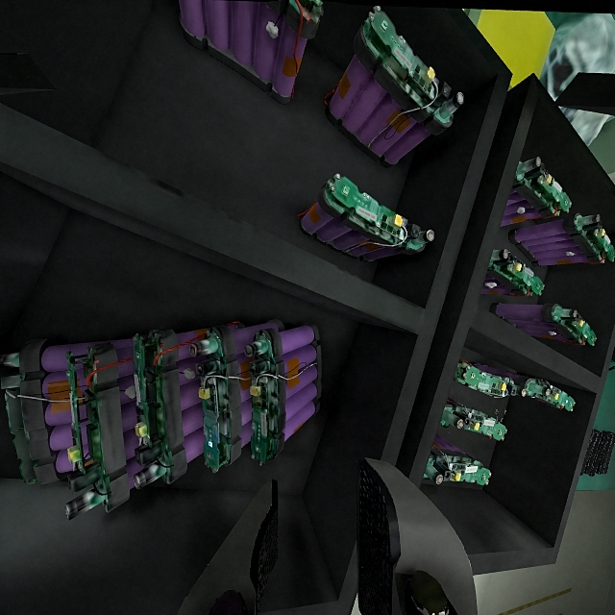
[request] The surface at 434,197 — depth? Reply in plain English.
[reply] From the lens, the surface at 434,197 is about 23.6 centimeters away.
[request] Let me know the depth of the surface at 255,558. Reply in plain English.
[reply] The z-distance from the camera to the surface at 255,558 is 6.5 centimeters.
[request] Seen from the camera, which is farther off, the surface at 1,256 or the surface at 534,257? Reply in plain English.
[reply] Of the surface at 1,256 and the surface at 534,257, the one farther from the camera is the surface at 534,257.
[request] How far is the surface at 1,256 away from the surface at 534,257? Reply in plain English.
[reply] The 3D distance between the surface at 1,256 and the surface at 534,257 comes to 69.1 centimeters.
